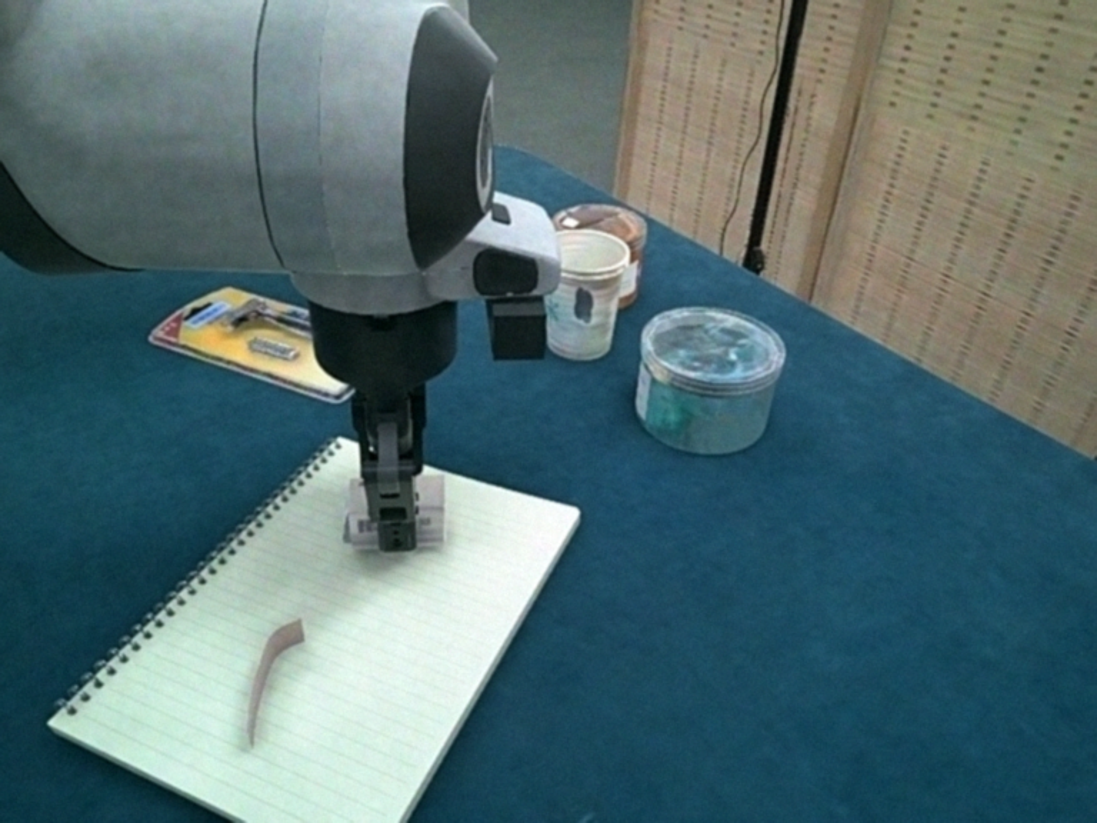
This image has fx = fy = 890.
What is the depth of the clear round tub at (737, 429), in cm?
64.1
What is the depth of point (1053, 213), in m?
1.08
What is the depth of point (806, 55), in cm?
126.9
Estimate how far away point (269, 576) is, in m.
0.52
